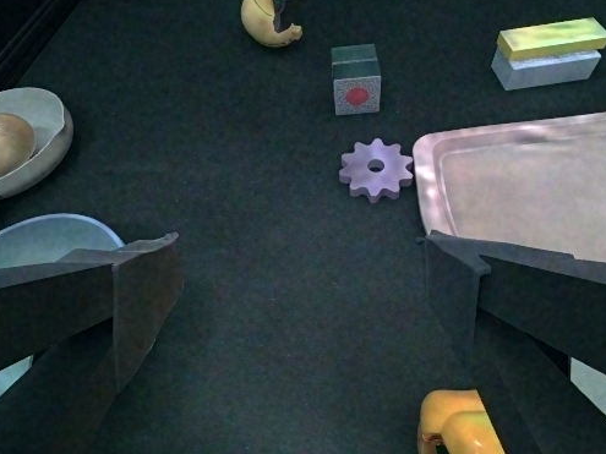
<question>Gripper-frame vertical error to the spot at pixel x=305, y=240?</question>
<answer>Shift 7 cm down.</answer>
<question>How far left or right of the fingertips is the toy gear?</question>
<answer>4 cm right, roughly.</answer>
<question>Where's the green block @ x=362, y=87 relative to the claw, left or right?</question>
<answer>Right!</answer>
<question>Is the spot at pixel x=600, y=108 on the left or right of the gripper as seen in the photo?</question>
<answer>Right, as far as I can tell.</answer>
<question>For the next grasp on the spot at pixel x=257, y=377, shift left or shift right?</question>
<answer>That's left.</answer>
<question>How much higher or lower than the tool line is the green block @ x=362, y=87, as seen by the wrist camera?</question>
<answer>Estimate: 2 cm up.</answer>
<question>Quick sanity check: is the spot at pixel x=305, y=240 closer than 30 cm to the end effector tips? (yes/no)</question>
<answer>yes</answer>
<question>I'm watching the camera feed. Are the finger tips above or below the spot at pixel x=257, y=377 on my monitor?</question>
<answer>In the picture, the finger tips are above the spot at pixel x=257, y=377.</answer>
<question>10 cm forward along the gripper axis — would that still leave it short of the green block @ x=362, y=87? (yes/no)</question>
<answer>yes</answer>
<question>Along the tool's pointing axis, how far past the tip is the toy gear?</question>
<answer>Roughly 17 cm ahead of the tips.</answer>
